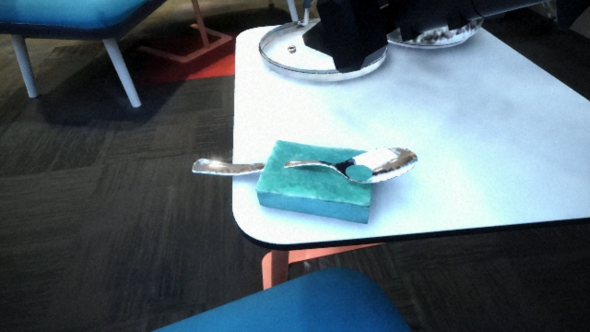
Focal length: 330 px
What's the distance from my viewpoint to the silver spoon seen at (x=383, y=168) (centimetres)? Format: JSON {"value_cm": 24.2}
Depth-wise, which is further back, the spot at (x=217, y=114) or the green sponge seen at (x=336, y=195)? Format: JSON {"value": "spot at (x=217, y=114)"}
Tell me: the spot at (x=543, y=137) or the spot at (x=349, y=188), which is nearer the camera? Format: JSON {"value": "spot at (x=349, y=188)"}
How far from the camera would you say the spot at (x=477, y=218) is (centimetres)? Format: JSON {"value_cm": 23.3}
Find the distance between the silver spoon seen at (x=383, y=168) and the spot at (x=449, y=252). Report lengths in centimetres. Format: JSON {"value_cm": 79.7}
